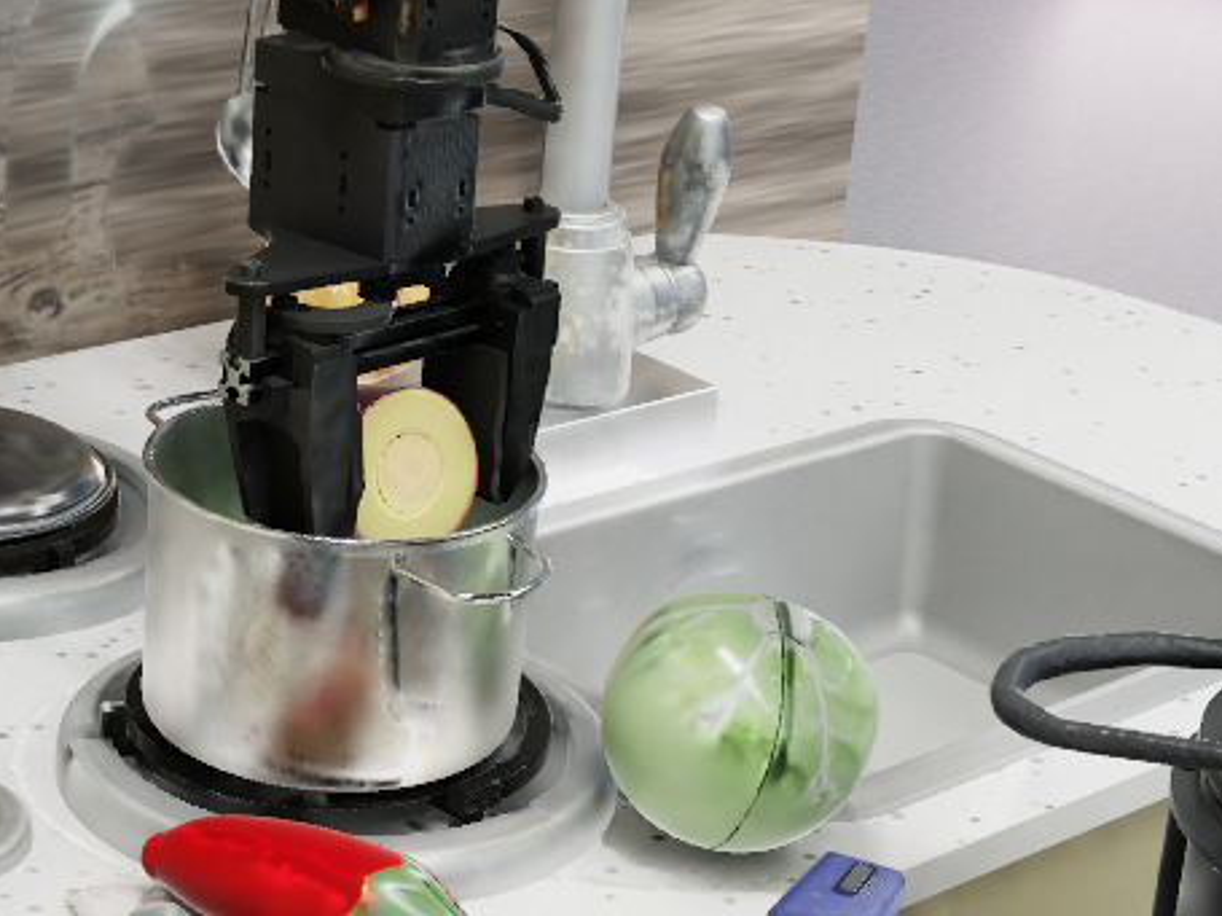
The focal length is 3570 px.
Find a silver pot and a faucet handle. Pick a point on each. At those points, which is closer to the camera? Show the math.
Silver pot: at (269, 699), depth ~ 79.6 cm
Faucet handle: at (678, 229), depth ~ 108.2 cm
Comparison: 79.6 < 108.2
Closer: silver pot
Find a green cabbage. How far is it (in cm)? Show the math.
Pixel: (715, 664)
Edge pixels: (694, 842), (738, 591)
Apparent span = sqrt((738 - 694)**2 + (842 - 591)**2) = 255 px
Real span ~ 5.9 cm
Distance from the camera = focal length * real span / apparent span = 3570 * 5.9 / 255 = 82.6 cm
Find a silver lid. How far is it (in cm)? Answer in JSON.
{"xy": [41, 466], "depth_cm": 95.0}
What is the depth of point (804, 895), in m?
0.670
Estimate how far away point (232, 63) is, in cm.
111.9
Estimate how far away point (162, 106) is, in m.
1.104
